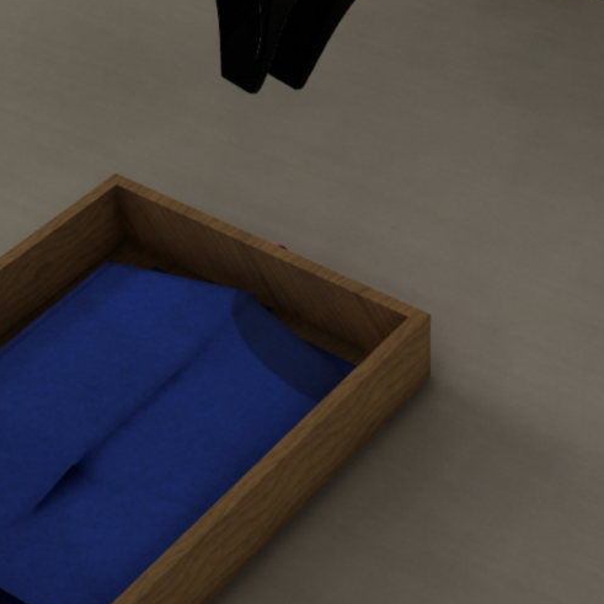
1. Check which of point [65, 91] and point [239, 534] is farther from the camera. Tell me briefly.
I'd go with point [65, 91].
2. What's the distance from my viewpoint to point [369, 336]? Tell me briefly.
It's 801 millimeters away.
3. Report the depth value at point [91, 193]. Tell me briefly.
That's 863 millimeters.
4. distance camera point [76, 493]
Tell me briefly.
722 millimeters, roughly.
5. Tell me how far into the scene point [272, 308] sits, measured from the camera. Tell me briefly.
It's about 823 millimeters away.
6. depth of point [277, 331]
Tell me briefly.
796 millimeters, roughly.
